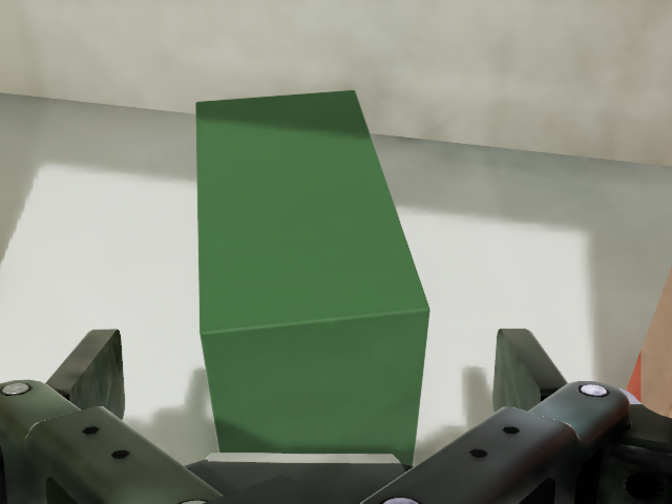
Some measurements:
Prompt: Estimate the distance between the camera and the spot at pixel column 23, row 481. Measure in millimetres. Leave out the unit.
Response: 121

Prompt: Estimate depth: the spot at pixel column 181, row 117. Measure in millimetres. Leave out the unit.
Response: 436

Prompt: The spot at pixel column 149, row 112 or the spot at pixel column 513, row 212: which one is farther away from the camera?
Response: spot at pixel column 149, row 112

